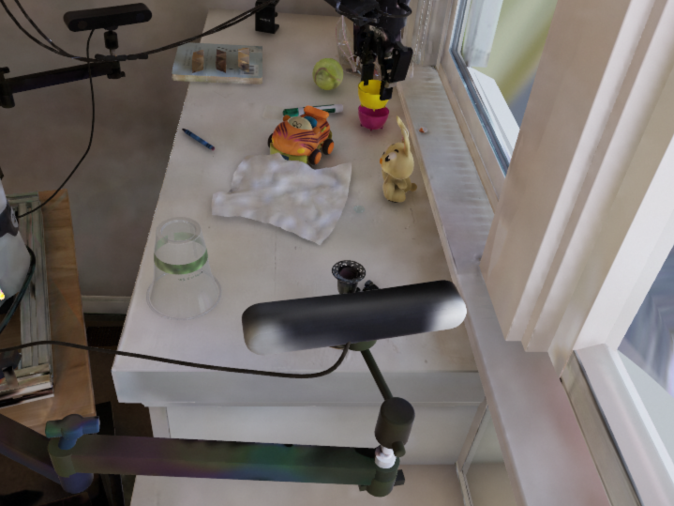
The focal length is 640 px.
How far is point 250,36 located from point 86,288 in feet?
3.703

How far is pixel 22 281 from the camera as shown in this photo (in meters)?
1.075

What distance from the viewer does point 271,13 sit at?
4.883 ft

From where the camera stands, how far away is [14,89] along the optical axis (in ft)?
4.188

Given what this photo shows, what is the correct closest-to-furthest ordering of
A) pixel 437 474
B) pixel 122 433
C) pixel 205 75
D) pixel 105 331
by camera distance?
pixel 437 474
pixel 205 75
pixel 122 433
pixel 105 331

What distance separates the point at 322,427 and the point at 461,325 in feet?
0.754

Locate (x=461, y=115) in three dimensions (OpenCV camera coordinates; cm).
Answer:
(21.6, -23.9, 109.9)

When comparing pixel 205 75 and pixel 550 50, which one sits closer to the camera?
pixel 550 50

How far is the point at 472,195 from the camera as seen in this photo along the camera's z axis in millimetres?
946

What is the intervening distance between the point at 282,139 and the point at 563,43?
0.570 meters

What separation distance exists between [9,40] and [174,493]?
1.311m

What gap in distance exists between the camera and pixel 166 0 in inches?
62.94

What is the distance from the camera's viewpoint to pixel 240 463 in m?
0.496

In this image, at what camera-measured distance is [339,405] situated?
82.1 centimetres

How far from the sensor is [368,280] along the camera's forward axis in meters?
0.874

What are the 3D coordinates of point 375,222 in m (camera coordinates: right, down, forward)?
(0.060, -0.048, 0.997)

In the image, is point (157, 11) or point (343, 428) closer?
point (343, 428)

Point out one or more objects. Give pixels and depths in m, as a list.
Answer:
- pale yellow bunny toy (394, 182): 1.016 m
- clear container (188, 273): 0.781 m
- orange toy car (307, 128): 1.079 m
- white crumpled sheet (263, 182): 1.032 m
